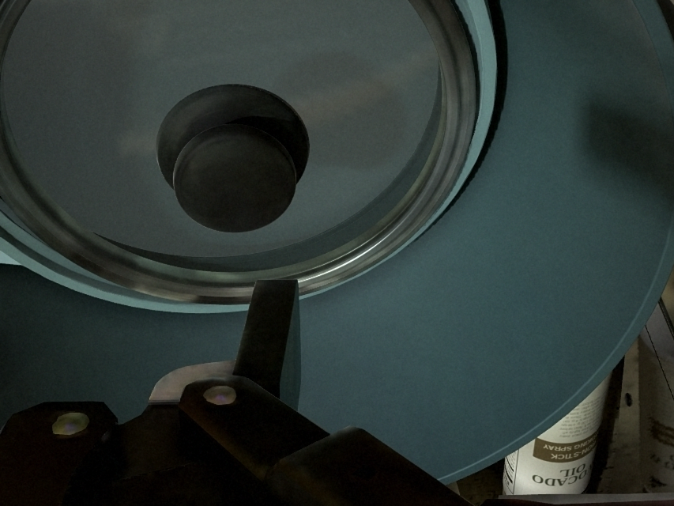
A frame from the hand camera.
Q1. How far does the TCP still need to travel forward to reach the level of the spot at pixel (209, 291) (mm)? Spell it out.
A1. One hundred ninety-six millimetres

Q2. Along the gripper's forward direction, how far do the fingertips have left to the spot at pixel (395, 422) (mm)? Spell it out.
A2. One hundred seventy-one millimetres

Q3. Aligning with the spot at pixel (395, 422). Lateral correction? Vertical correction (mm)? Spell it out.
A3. Left twenty-one millimetres and down one hundred forty-four millimetres

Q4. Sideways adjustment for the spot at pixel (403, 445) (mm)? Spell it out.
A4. Left eighteen millimetres

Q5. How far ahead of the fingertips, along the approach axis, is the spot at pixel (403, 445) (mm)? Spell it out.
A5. One hundred sixty-one millimetres

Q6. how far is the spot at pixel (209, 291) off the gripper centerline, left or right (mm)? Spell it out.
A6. Left one hundred two millimetres

